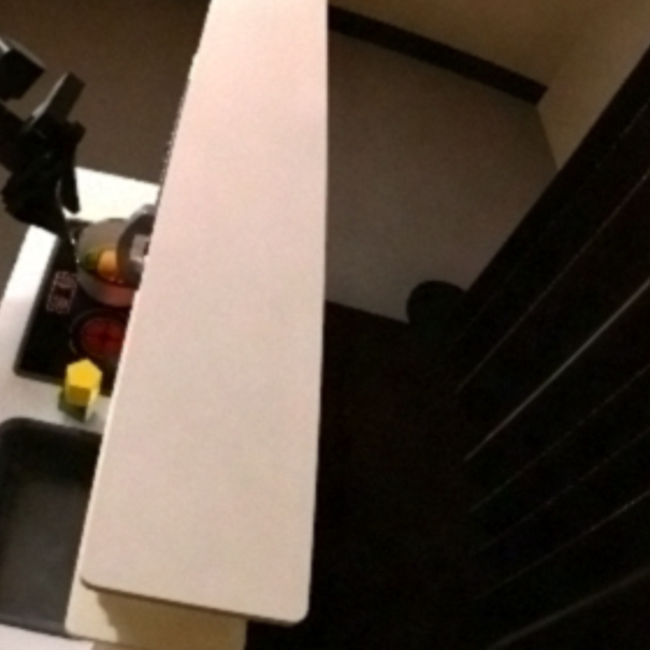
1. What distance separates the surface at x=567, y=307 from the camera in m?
1.48 metres
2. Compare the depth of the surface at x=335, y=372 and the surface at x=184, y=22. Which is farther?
the surface at x=184, y=22
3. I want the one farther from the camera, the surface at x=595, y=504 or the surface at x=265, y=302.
the surface at x=595, y=504
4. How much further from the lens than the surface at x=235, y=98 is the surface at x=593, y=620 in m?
0.49 metres
